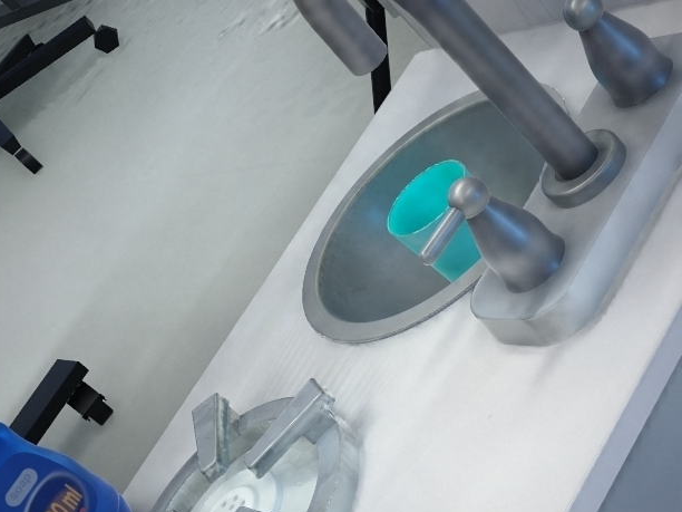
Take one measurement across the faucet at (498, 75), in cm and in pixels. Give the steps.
Actual span ~ 1.9 cm
Opposite edges: (482, 92), (517, 59)
Span in pixels = sqrt((517 - 482)**2 + (92 - 59)**2) = 48 px
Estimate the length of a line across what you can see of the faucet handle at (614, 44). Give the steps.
Actual span ~ 2.4 cm
Opposite edges: (588, 62), (638, 28)
Span in pixels = sqrt((638 - 588)**2 + (62 - 28)**2) = 60 px
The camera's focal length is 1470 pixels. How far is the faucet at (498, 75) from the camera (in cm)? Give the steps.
Distance = focal length * actual span / span in pixels = 1470 * 1.9 / 48 = 58.2 cm
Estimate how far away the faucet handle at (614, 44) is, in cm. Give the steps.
Distance = focal length * actual span / span in pixels = 1470 * 2.4 / 60 = 58.8 cm
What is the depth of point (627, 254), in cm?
58.3
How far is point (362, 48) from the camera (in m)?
0.642
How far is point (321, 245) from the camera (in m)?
0.772
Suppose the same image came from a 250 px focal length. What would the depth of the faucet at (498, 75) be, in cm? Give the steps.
Distance = focal length * actual span / span in pixels = 250 * 1.9 / 48 = 9.9 cm
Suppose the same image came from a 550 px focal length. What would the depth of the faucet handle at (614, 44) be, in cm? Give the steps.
Distance = focal length * actual span / span in pixels = 550 * 2.4 / 60 = 22.0 cm
